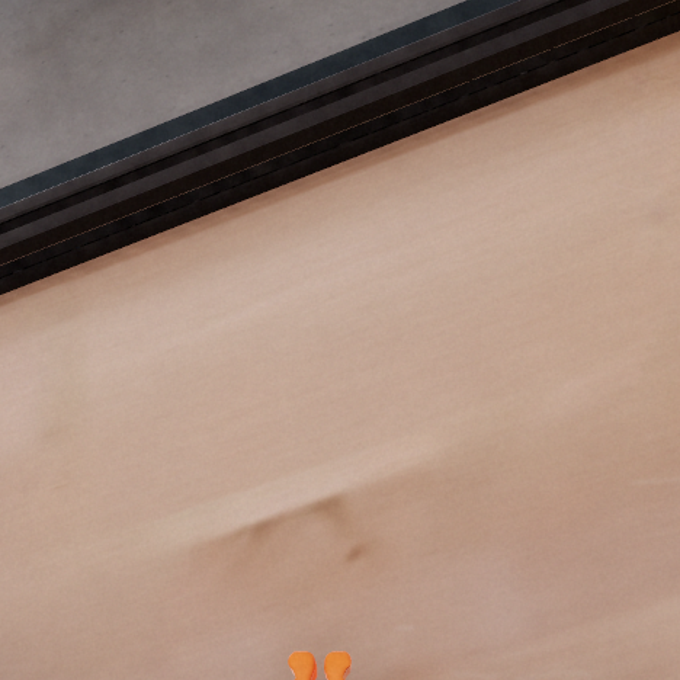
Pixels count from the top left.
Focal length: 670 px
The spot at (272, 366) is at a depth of 0.199 m.
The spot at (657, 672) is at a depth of 0.137 m.
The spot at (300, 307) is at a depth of 0.207 m.
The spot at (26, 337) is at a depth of 0.231 m.
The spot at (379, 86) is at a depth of 0.215 m.
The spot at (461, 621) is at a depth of 0.152 m.
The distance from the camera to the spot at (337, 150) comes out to 0.226 m.
